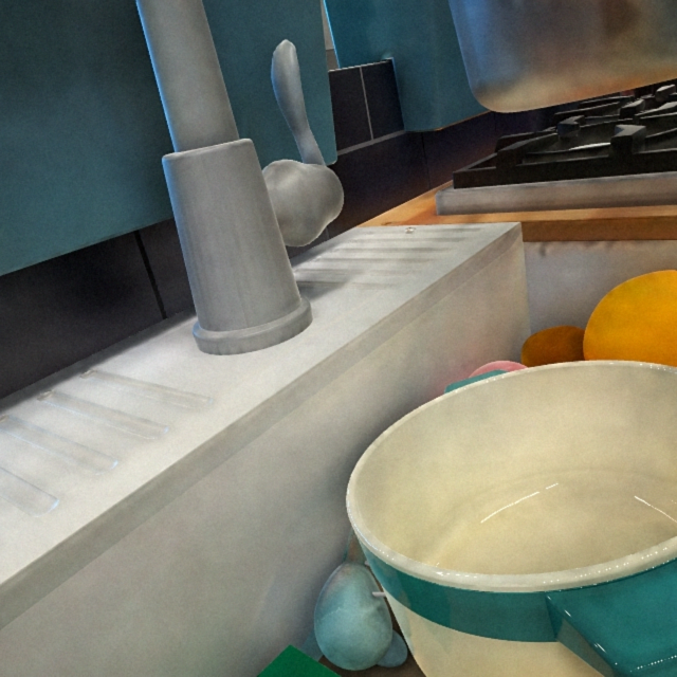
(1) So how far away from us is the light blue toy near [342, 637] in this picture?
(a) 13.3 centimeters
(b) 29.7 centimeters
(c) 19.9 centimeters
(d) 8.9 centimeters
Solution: (c) 19.9 centimeters
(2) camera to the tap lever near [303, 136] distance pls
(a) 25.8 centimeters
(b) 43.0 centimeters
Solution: (a) 25.8 centimeters
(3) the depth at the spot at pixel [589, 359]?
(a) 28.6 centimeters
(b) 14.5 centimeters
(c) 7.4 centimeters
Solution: (a) 28.6 centimeters
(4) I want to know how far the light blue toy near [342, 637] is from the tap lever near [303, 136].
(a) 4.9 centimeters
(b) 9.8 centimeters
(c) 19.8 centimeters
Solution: (c) 19.8 centimeters
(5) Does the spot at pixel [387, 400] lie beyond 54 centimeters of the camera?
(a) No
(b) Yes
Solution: (a) No
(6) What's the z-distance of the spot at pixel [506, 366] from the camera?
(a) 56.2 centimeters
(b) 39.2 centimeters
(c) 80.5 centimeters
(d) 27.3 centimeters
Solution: (d) 27.3 centimeters
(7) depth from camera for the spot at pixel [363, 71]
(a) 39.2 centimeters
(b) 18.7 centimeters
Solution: (a) 39.2 centimeters
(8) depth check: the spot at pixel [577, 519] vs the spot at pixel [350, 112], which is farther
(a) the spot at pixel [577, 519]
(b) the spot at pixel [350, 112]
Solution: (b) the spot at pixel [350, 112]
